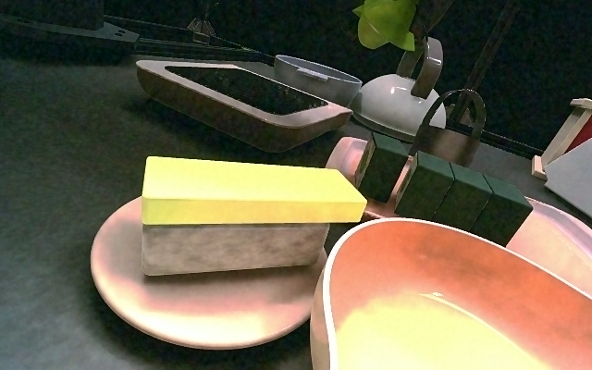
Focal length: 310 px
Question: For my depth test, please say which of the steel biscuit cutter @ 453,144 and the surface at 377,108 is the farther object. Use a full sentence.
Answer: Of the pair the steel biscuit cutter @ 453,144 and the surface at 377,108, the one farther out is the surface at 377,108.

Question: how far away is the green sushi slice @ 511,206 from the toy tabletop cooker @ 252,114
Use a full sentence.
Answer: The toy tabletop cooker @ 252,114 and the green sushi slice @ 511,206 are 6.4 inches apart.

Question: how far away is the steel biscuit cutter @ 453,144 from the surface at 161,296
Use a full sentence.
Answer: The segment joining the surface at 161,296 and the steel biscuit cutter @ 453,144 has a length of 10.4 inches.

Question: Find the depth of the surface at 462,64. Use a full sentence.
Answer: The surface at 462,64 is at a depth of 21.7 inches.

Question: I need to know which is nearer the camera, the surface at 161,296 or the toy tabletop cooker @ 252,114. Use a full sentence.
Answer: Measured from the camera, the closer of the surface at 161,296 and the toy tabletop cooker @ 252,114 is the surface at 161,296.

Question: Find the depth of the surface at 87,319. Use a full sentence.
Answer: The camera's distance to the surface at 87,319 comes out to 3.5 inches.

